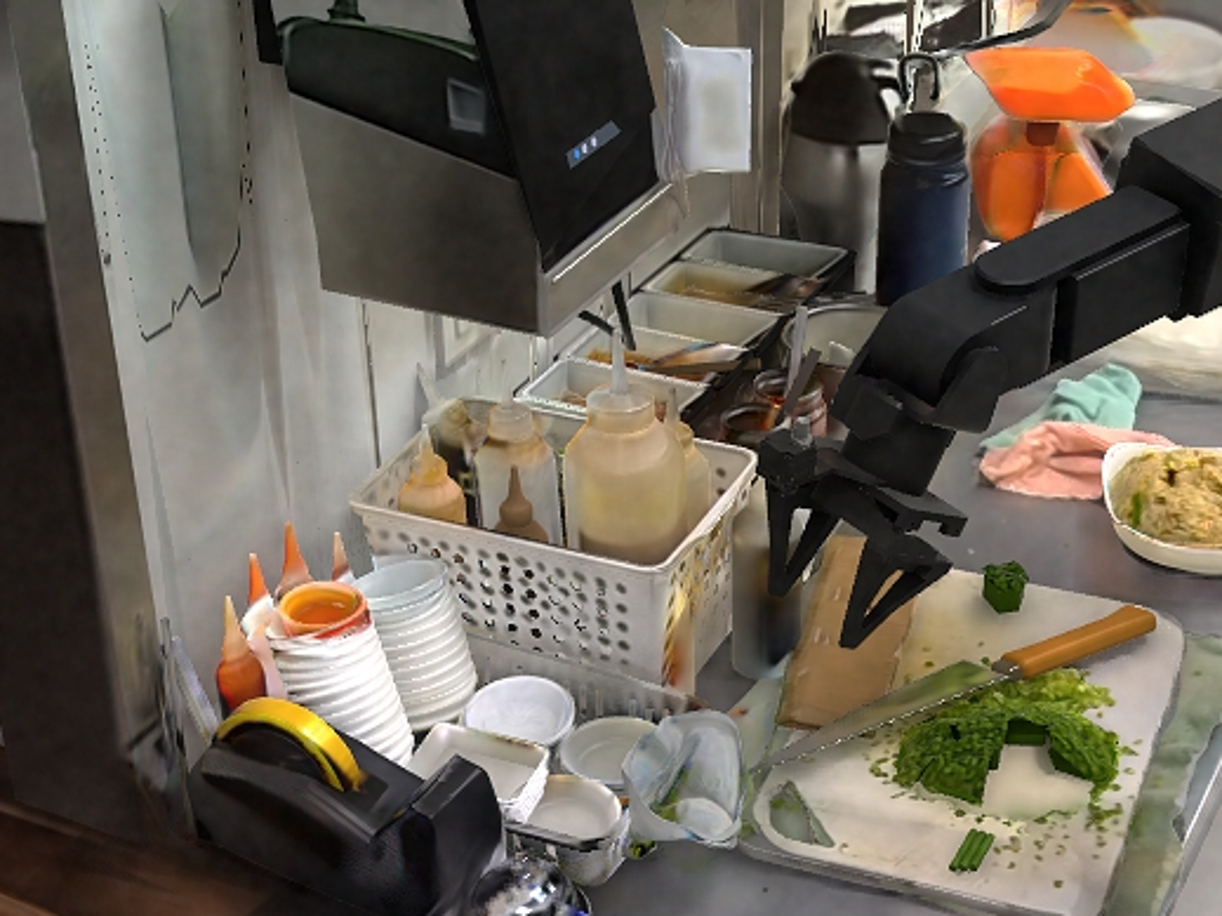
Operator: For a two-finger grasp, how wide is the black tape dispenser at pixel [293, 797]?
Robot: 0.3 ft
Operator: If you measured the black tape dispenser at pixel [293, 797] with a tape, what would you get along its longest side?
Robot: 0.6 ft
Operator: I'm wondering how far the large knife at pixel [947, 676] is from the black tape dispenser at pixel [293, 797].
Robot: 1.6 ft
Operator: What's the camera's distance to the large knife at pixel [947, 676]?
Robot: 5.0 ft
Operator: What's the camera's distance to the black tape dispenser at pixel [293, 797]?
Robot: 4.4 ft
